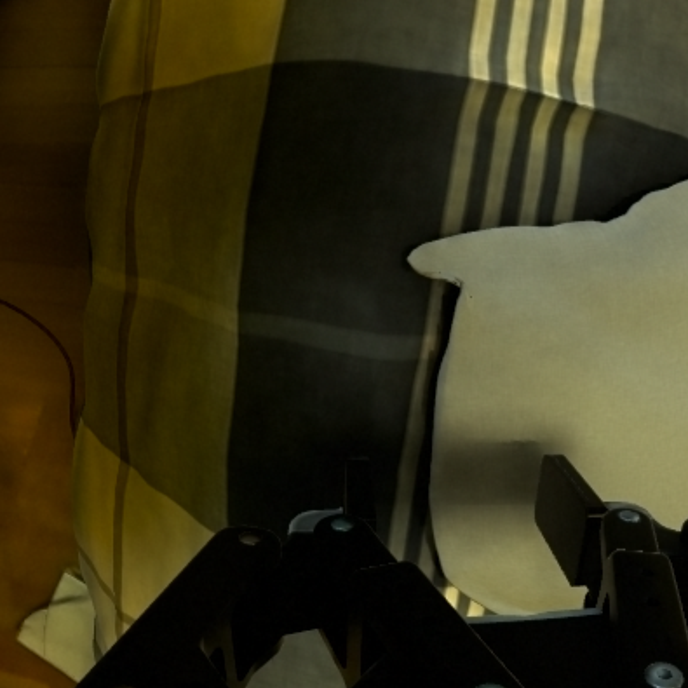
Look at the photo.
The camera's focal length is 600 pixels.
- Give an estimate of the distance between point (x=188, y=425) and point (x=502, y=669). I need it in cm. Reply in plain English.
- A straight line from point (x=188, y=425) to point (x=502, y=669) would be 15.3 cm long.
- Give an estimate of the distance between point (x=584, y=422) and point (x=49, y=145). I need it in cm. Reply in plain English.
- A straight line from point (x=584, y=422) to point (x=49, y=145) would be 81.7 cm long.
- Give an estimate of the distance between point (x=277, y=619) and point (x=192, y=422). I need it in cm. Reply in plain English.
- A straight line from point (x=277, y=619) to point (x=192, y=422) would be 10.2 cm long.
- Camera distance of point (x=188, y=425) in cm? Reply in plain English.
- Seen from the camera, point (x=188, y=425) lies at a depth of 20.2 cm.
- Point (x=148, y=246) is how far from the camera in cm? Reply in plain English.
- Point (x=148, y=246) sits 21.8 cm from the camera.
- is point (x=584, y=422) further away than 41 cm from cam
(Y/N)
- N.
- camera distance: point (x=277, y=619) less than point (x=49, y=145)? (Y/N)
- Y.
